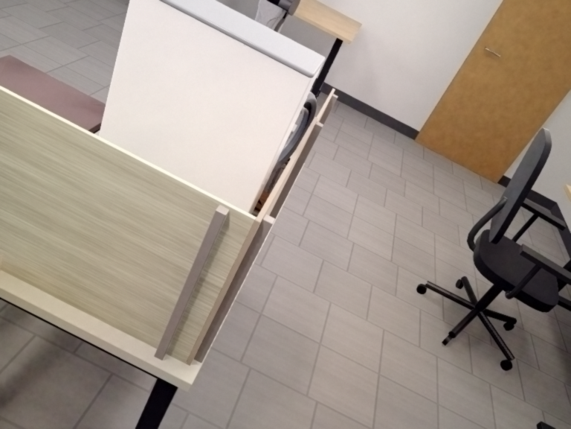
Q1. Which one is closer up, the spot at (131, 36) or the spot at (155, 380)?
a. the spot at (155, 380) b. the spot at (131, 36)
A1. b

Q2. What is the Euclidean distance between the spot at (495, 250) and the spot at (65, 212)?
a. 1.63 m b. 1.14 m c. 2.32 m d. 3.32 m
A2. c

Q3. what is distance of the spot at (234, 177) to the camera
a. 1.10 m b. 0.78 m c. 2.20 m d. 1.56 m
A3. a

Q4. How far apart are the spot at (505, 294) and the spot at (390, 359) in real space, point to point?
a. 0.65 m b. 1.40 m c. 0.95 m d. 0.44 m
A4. a

